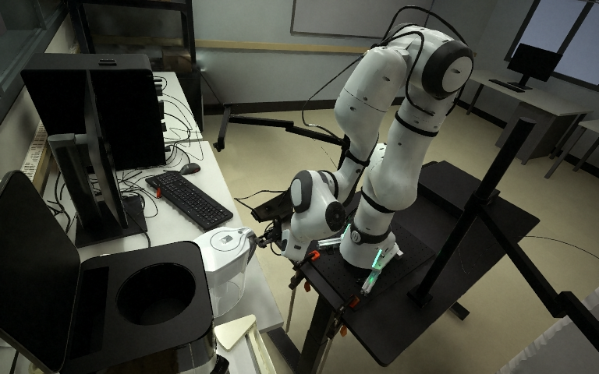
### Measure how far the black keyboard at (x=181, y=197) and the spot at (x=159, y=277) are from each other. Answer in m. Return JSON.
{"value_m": 0.87}

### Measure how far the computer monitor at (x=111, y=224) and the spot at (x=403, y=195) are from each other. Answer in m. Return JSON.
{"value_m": 1.11}

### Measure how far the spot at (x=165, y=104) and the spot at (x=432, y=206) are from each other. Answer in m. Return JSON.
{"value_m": 1.89}

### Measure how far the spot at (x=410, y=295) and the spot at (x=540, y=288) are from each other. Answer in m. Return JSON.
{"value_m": 0.47}

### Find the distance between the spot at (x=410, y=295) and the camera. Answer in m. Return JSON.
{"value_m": 1.00}

